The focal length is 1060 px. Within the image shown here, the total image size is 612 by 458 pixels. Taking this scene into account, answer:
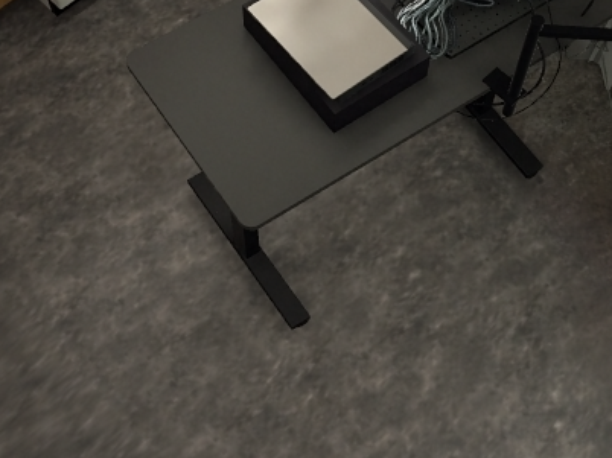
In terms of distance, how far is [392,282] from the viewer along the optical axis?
11.249ft

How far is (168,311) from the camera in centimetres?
339.3

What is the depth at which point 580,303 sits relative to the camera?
3.40 metres

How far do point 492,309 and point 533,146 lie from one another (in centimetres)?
62.3

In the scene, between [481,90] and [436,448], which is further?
[436,448]

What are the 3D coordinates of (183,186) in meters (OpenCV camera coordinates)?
(-0.409, -0.143, 3.573)

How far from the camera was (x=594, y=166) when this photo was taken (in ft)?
11.80

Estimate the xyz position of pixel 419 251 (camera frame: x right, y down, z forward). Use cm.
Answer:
(37.2, 7.5, 347.2)

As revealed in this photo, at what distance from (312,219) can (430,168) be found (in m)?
0.44

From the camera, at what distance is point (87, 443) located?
3.22m

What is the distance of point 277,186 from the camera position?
8.506 ft

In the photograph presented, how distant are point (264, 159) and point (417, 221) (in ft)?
3.35

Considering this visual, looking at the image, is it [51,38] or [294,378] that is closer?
[294,378]

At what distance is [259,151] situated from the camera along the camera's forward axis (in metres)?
2.63

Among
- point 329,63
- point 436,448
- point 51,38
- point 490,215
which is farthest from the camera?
point 51,38

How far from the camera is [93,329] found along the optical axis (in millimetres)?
3370

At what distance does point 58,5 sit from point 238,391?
59.31 inches
